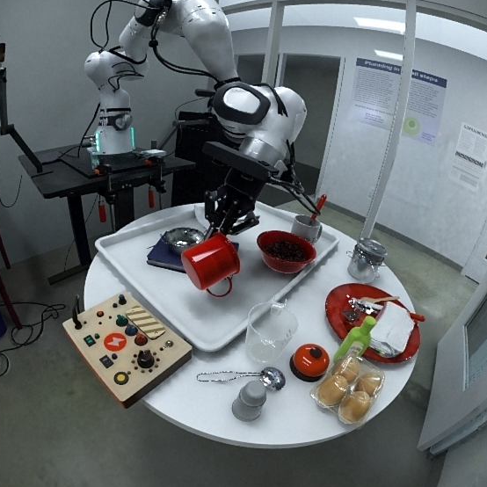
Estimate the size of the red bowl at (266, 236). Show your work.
Physical size ~ 14.3 cm
Edge pixels: (256, 242), (311, 261)
Size in the image = sqrt((311 - 256)**2 + (261 - 242)**2) = 58 px
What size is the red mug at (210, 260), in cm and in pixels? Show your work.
Physical size ~ 10.9 cm
Edge pixels: (200, 243), (229, 292)
Size in the image = sqrt((229 - 200)**2 + (292 - 243)**2) = 57 px
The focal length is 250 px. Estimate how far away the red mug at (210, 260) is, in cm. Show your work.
Distance from the camera = focal length * physical size / size in the image = 250 * 10.9 / 57 = 47.8 cm
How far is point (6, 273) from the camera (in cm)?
143.3
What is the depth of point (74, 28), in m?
1.099
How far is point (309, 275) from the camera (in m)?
0.654
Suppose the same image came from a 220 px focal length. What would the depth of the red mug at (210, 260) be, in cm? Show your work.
Distance from the camera = focal length * physical size / size in the image = 220 * 10.9 / 57 = 42.1 cm
